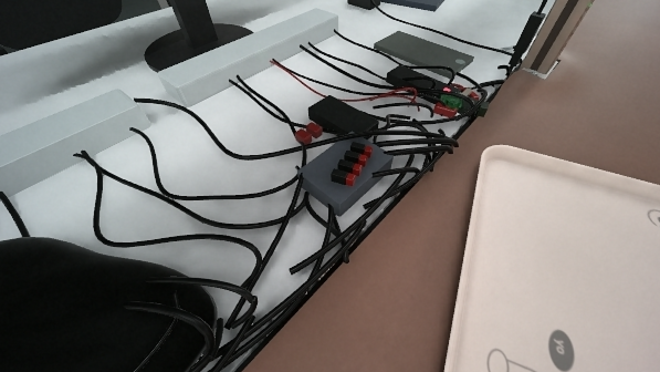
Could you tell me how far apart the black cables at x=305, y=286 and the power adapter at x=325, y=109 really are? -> Roughly 23.4 cm
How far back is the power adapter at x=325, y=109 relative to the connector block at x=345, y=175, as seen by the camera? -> Roughly 9.9 cm
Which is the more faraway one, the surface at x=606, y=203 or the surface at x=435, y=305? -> The surface at x=606, y=203
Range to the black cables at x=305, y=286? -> Roughly 21.7 cm
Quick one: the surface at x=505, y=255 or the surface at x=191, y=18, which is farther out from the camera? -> The surface at x=191, y=18
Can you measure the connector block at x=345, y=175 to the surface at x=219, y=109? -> Roughly 24.2 cm
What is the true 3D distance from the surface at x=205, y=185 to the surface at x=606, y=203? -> Roughly 42.2 cm
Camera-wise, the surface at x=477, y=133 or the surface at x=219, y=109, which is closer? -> The surface at x=477, y=133
